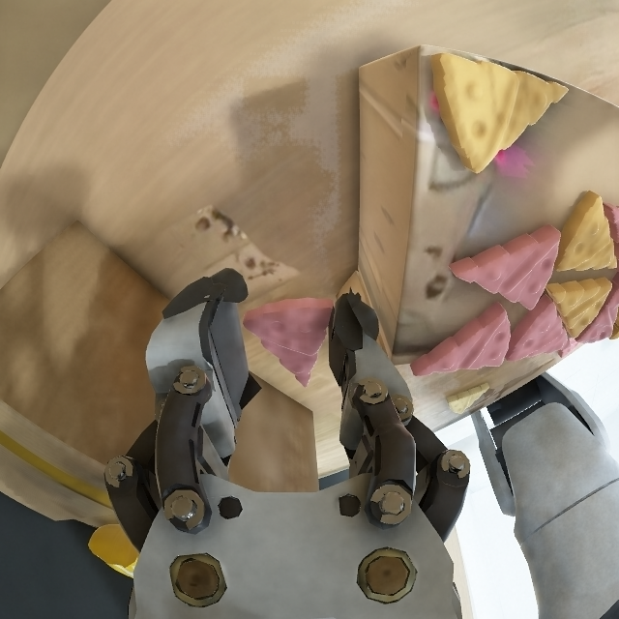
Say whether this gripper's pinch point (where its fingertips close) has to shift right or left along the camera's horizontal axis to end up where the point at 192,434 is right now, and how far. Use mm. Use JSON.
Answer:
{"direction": "left", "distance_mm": 18}

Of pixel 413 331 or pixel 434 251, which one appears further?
pixel 413 331

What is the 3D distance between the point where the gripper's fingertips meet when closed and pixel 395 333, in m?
0.05

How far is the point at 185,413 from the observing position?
0.07 meters

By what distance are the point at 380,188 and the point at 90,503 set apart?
267mm

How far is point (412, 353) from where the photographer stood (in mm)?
138

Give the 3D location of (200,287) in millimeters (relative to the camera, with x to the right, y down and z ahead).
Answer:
(-33, -7, 93)

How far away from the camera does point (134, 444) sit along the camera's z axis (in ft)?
0.26

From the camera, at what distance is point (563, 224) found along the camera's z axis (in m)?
0.10

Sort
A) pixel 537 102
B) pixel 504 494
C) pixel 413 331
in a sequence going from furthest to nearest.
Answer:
1. pixel 504 494
2. pixel 413 331
3. pixel 537 102

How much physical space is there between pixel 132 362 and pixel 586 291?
242 millimetres

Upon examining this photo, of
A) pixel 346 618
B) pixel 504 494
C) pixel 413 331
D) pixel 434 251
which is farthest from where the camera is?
pixel 504 494

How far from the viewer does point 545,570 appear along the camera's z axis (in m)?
0.27

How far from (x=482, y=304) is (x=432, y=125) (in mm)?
78

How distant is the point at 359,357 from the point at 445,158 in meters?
0.07

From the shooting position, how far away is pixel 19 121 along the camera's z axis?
4.86 inches

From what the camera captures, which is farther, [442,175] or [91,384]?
[91,384]

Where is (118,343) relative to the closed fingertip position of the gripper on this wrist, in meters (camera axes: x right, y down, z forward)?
(-0.100, 0.020, 0.027)

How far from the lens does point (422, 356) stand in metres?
0.14

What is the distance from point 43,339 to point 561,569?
2.031 ft

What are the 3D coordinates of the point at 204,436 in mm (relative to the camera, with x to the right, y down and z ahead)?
(-26, 31, 71)

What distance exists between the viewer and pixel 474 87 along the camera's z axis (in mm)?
64

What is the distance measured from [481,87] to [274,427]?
25.3 cm

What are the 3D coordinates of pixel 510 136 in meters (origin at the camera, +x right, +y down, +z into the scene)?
(0.060, -0.052, 0.073)

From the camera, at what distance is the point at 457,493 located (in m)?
0.07

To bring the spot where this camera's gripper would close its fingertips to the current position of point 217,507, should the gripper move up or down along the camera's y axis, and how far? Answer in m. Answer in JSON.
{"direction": "down", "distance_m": 0.044}

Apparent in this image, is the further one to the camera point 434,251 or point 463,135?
point 434,251
